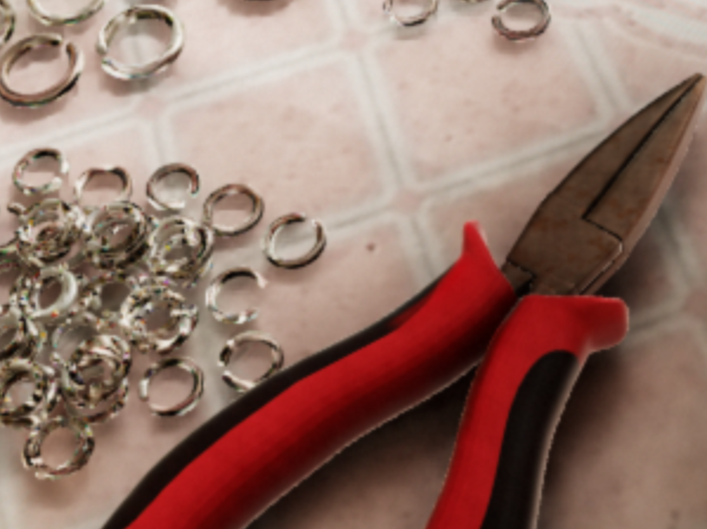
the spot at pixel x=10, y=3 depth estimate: 281 millimetres
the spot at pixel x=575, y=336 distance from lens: 212 millimetres
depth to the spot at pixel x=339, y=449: 217 millimetres
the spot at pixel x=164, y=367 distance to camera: 234 millimetres
